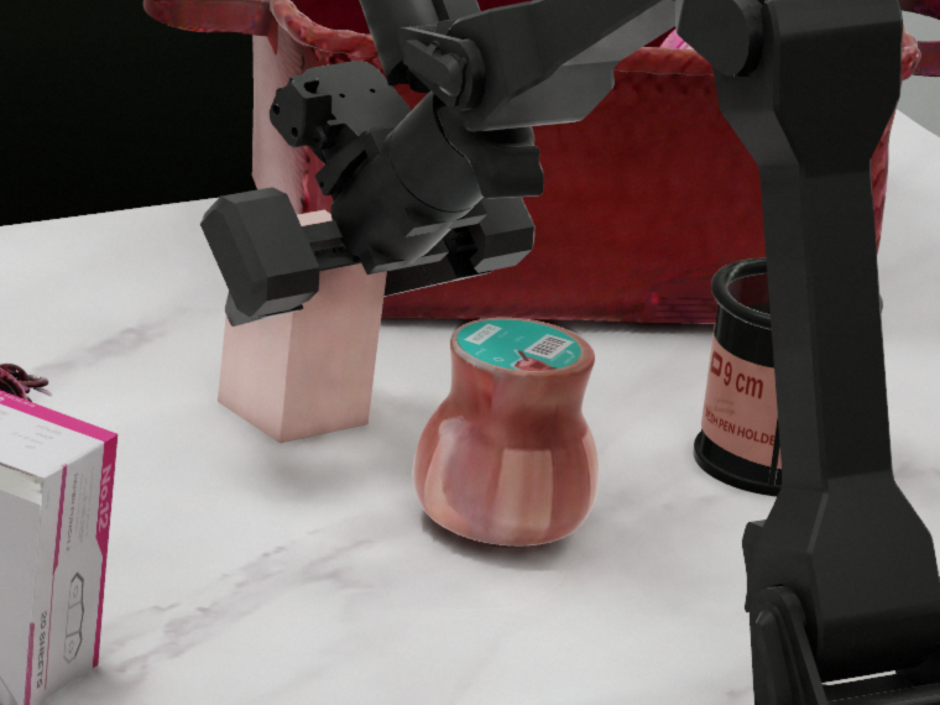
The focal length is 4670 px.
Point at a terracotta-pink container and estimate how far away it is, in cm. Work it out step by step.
Location: (497, 407)
Edge pixels: (505, 318), (505, 547)
Apparent span = 547 - 318 = 229 px
Actual span ~ 12.0 cm
Depth = focal length * actual span / apparent span = 4670 * 12.0 / 229 = 244.7 cm
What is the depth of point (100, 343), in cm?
258.6
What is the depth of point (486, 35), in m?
2.277
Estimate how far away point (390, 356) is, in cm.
260.9
